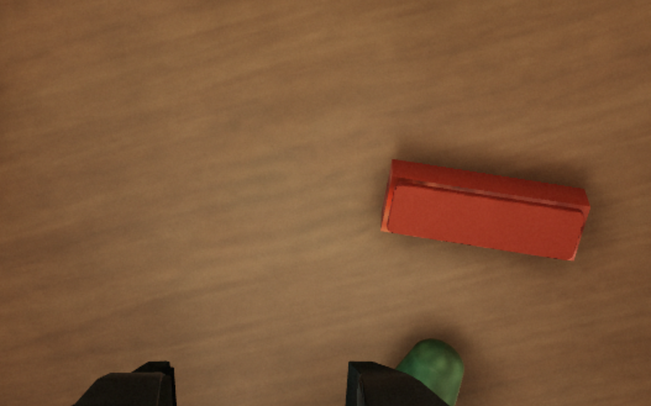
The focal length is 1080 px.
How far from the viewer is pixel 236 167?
27.0 cm

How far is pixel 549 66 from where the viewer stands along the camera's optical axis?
0.833 feet

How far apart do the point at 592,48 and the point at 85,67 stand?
0.119 meters

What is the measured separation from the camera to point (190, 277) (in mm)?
286

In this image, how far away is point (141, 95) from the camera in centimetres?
26.3

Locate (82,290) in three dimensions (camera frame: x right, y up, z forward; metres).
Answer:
(-0.066, -0.024, 0.290)

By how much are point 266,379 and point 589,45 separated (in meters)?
0.125

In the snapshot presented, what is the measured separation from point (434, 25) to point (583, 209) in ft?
0.185

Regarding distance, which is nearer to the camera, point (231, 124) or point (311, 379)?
point (231, 124)

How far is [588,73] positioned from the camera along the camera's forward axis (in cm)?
25.4

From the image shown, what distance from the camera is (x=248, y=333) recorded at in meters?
0.294

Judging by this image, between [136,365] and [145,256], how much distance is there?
37mm

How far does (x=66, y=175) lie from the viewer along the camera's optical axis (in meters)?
0.274

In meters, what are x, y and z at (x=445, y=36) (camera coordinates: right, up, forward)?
(0.028, 0.038, 0.252)

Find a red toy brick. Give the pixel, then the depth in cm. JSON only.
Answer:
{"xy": [408, 201], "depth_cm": 25.9}

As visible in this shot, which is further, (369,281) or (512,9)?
(369,281)

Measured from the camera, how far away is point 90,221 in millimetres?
280

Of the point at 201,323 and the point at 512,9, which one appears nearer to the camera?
the point at 512,9
